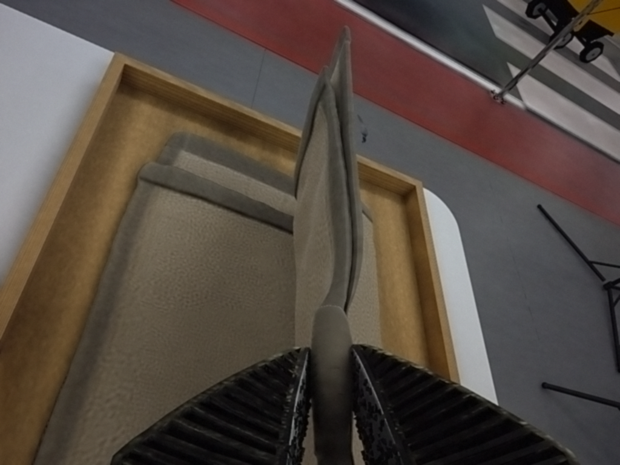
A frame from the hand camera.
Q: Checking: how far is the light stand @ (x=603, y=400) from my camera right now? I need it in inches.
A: 59.1in
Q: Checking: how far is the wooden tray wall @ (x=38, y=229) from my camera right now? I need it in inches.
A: 8.6in
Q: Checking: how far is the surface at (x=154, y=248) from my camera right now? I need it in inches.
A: 10.0in
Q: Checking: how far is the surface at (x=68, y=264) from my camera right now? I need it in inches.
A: 9.2in
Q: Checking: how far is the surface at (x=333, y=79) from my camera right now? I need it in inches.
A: 9.5in
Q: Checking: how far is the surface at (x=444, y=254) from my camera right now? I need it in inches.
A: 16.0in
